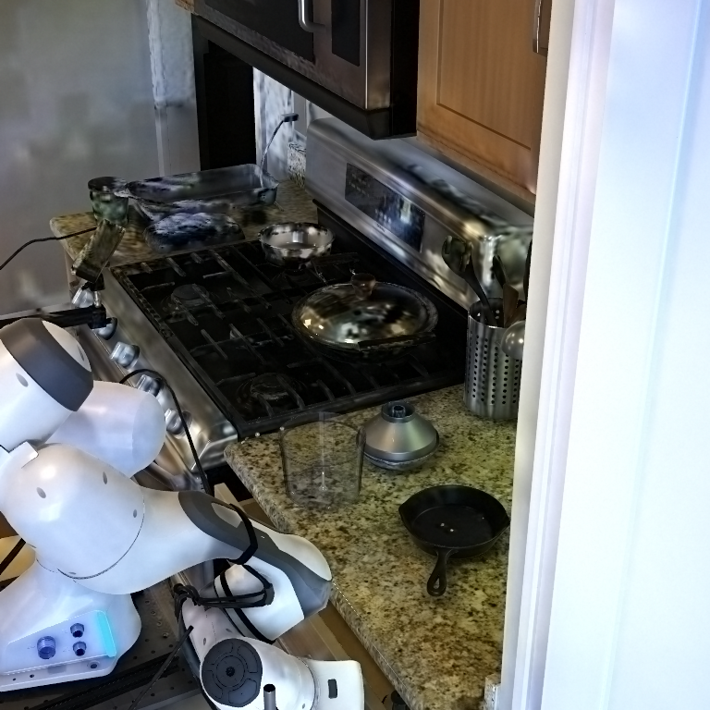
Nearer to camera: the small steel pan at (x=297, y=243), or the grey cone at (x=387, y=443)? the grey cone
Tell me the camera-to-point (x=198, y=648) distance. 1.27 m
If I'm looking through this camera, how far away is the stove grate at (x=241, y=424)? 1.97 m
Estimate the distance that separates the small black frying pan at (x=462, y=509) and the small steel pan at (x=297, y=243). 1.02 m
